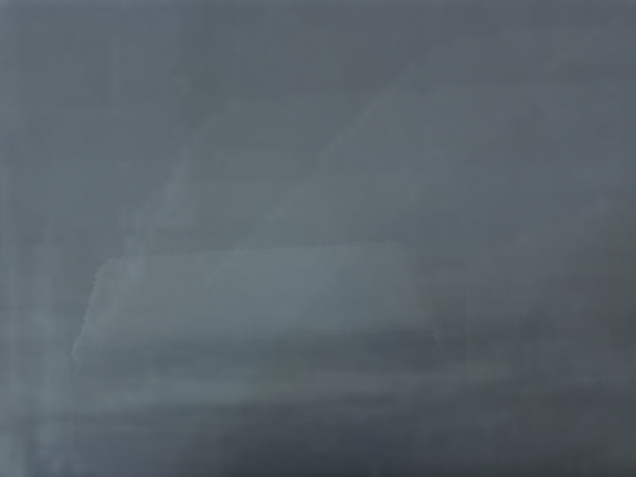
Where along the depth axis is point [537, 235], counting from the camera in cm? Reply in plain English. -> About 7.8 cm.
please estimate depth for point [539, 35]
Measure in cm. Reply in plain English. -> I'd estimate 6.5 cm.
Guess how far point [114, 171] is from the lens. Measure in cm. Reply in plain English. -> It's roughly 6.9 cm from the lens.
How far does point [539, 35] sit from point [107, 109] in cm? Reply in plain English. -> approx 3.8 cm
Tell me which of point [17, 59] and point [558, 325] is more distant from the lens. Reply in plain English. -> My answer is point [558, 325].
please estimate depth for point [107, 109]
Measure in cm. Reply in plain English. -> About 6.6 cm from the camera.
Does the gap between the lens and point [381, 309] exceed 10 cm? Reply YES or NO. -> NO
